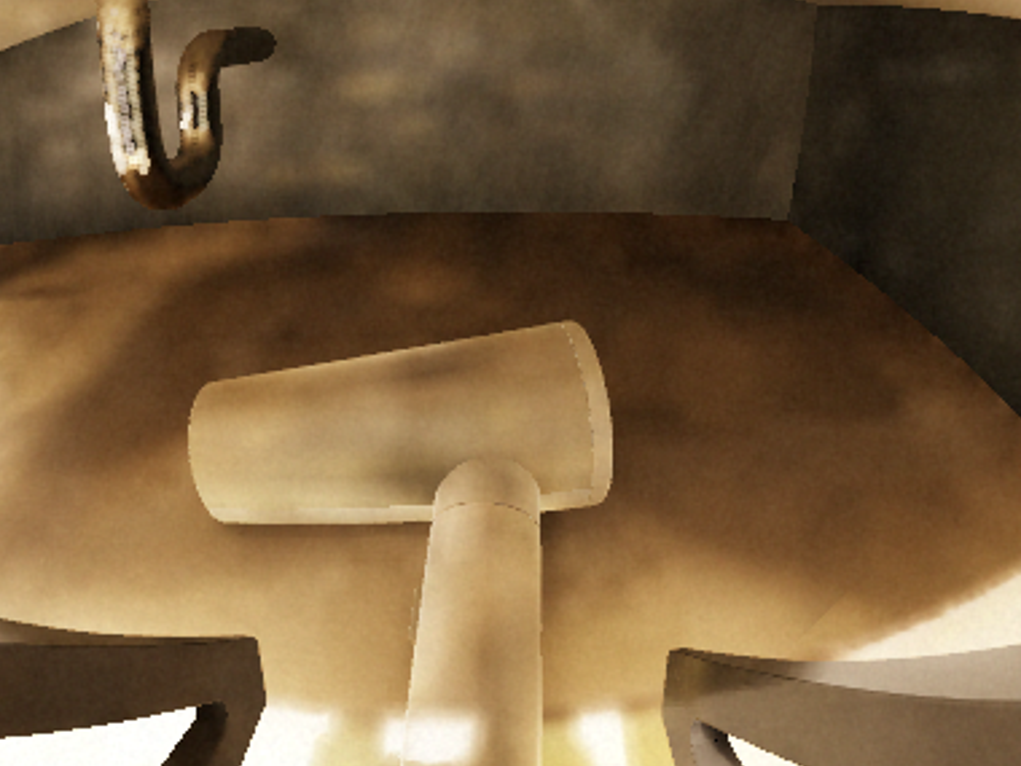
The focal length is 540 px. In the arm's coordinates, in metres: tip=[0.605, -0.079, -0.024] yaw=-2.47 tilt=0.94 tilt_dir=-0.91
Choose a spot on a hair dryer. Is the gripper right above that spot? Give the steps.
Hair dryer: at (476, 654)
Spot straight below the gripper: (467, 751)
Error right in the image ≈ 0.001 m
Error up in the image ≈ 0.026 m
Image right, in the arm's axes = (cos(yaw), sin(yaw)) = (cos(-2.47), sin(-2.47)) = (-0.783, -0.622)
Image up, in the arm's axes = (-sin(yaw), cos(yaw)) = (0.622, -0.783)
Move = error right * image right + error up * image up = 0.001 * (-0.783, -0.622) + 0.026 * (0.622, -0.783) = (0.015, -0.021) m
Target = tip + move = (0.605, -0.079) + (0.015, -0.021) = (0.620, -0.100) m
Length of the move = sqrt(0.015^2 + (-0.021)^2) = 0.026 m
Lined up (within 0.02 m)? 0.026 >= 0.02, so no
